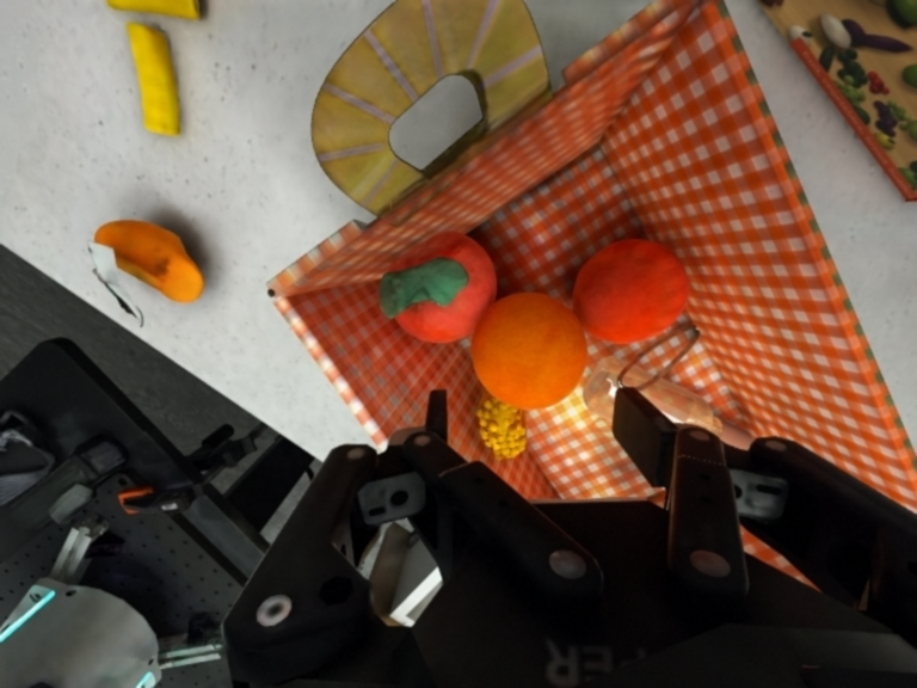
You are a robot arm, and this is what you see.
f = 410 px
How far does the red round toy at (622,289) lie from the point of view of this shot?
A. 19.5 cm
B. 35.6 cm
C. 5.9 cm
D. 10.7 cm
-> A
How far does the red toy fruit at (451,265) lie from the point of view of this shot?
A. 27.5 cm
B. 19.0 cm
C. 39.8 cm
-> B
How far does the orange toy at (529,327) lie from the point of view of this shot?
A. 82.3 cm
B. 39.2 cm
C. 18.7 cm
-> C
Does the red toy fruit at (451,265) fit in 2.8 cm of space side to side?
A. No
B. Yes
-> A
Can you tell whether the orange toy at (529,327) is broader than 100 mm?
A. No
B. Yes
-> A
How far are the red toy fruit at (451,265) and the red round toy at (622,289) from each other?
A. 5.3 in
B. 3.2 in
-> B
